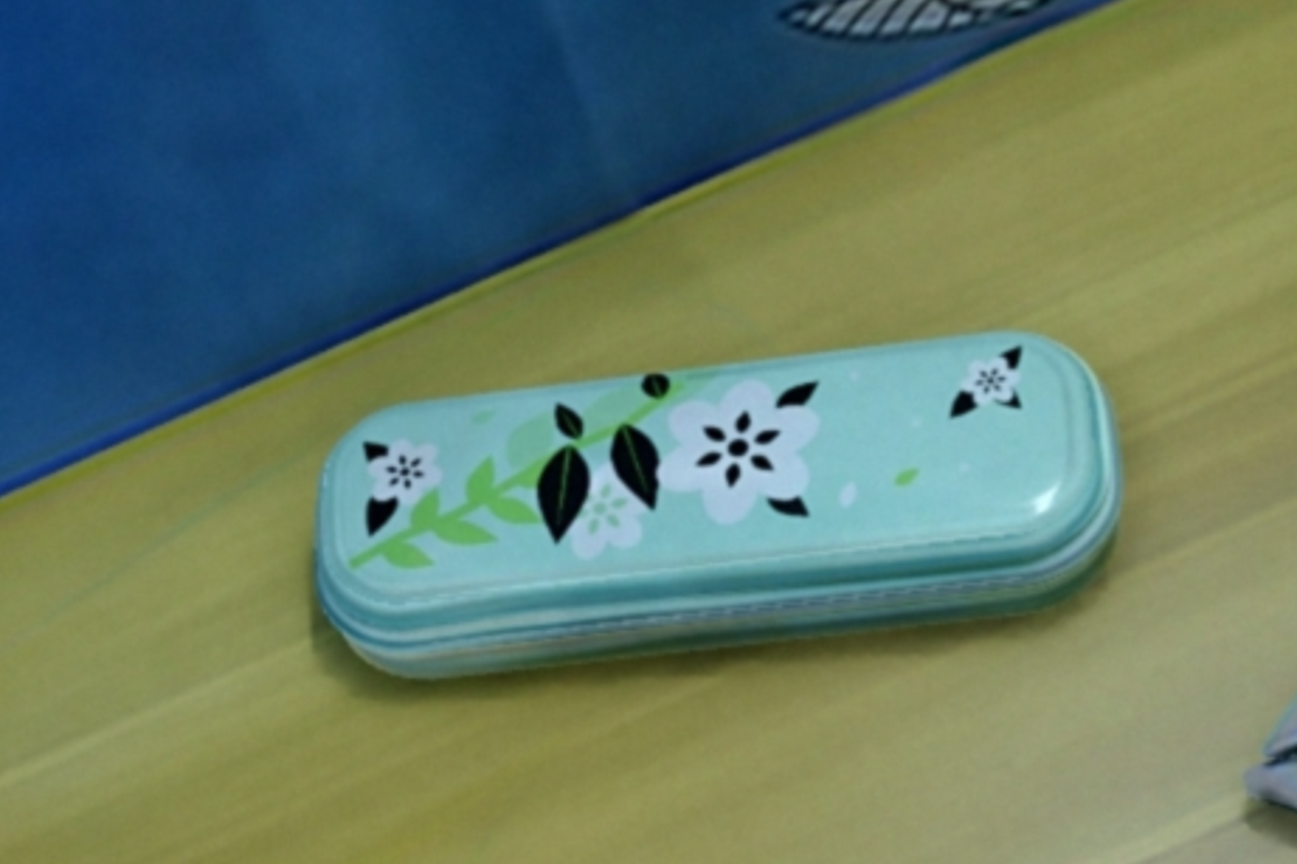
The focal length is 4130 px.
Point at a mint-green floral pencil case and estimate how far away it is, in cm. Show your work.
Pixel: (935, 533)
Edge pixels: (315, 550), (1122, 460)
Span in pixels = √((1122 − 315)² + (550 − 460)²) = 812 px
True span ≈ 22.3 cm
Depth = focal length × true span ÷ span in pixels = 4130 × 22.3 ÷ 812 = 113.4 cm
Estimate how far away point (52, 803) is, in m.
1.174
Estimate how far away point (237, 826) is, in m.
1.157
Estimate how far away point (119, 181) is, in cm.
113.9
